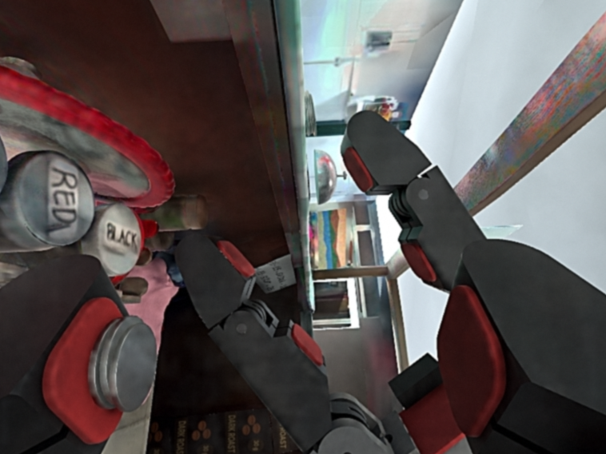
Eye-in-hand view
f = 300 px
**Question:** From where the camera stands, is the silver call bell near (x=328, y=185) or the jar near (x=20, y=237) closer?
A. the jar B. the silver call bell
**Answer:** A. the jar

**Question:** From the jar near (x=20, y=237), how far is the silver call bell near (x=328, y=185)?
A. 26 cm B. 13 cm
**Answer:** A. 26 cm

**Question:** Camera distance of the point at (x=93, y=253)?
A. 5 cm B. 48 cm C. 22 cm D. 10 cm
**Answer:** C. 22 cm

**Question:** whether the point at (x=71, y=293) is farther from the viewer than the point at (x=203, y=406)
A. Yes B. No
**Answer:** B. No

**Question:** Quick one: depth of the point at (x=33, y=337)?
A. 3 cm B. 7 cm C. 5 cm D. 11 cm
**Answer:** B. 7 cm

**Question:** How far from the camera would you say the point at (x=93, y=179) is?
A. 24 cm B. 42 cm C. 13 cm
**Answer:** A. 24 cm

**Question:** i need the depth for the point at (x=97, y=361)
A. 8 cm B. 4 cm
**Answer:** A. 8 cm

